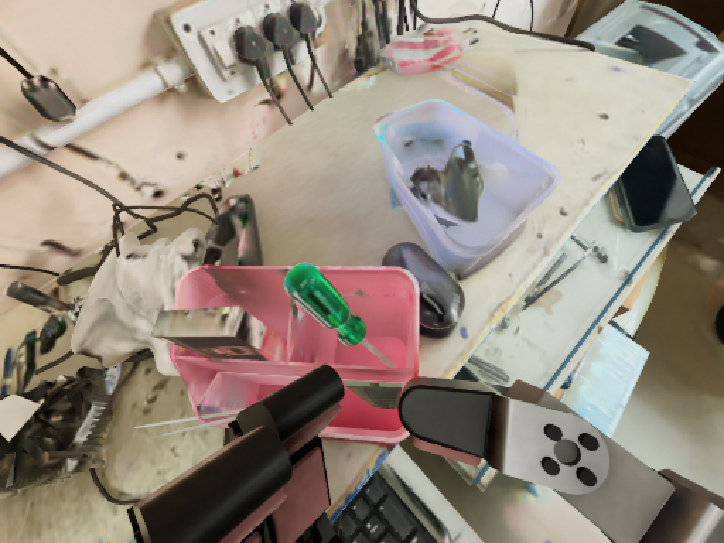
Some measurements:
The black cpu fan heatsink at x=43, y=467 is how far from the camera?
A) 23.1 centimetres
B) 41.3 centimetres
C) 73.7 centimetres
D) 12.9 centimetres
A)
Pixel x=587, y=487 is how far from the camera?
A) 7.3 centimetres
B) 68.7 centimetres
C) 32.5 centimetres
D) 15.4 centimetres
A)
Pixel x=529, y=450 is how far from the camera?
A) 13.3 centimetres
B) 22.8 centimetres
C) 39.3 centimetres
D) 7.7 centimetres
D)
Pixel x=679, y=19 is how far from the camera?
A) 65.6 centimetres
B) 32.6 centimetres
A)
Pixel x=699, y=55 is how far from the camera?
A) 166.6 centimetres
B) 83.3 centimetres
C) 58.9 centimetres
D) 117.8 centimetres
C)
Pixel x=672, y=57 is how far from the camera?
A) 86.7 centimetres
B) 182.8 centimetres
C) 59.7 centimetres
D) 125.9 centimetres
C)
